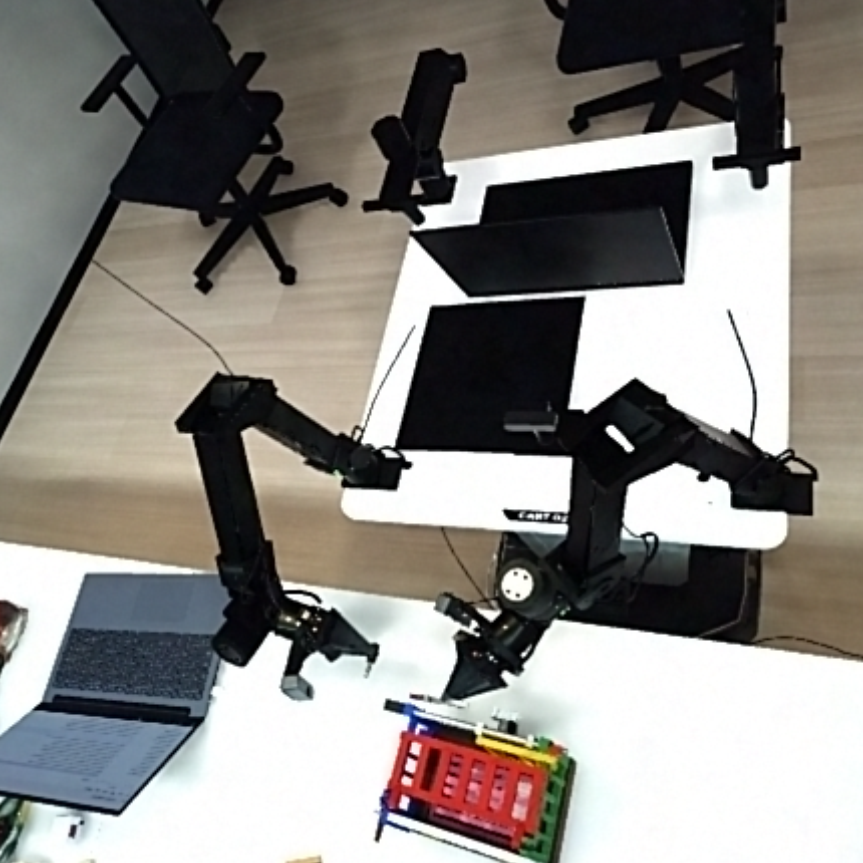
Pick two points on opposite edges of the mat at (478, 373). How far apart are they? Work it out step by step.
Real size ≈ 28.8 cm
Edges: (413, 371), (573, 376)
Size in pixels = sqrt((573 - 413)^2 + (376 - 371)^2) = 160 px
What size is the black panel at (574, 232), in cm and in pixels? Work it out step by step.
Real size ≈ 45.9 cm
Edges: (421, 248), (687, 222)
Size in pixels = sqrt((687 - 421)^2 + (248 - 222)^2) = 267 px
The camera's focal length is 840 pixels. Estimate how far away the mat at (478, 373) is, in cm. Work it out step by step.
Distance = focal length * real size / size in pixels = 840 * 28.8 / 160 = 151.2 cm
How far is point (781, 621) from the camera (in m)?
1.757
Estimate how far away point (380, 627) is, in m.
1.294
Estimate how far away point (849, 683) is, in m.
1.004
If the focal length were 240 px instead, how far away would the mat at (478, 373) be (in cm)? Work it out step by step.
Distance = focal length * real size / size in pixels = 240 * 28.8 / 160 = 43.2 cm
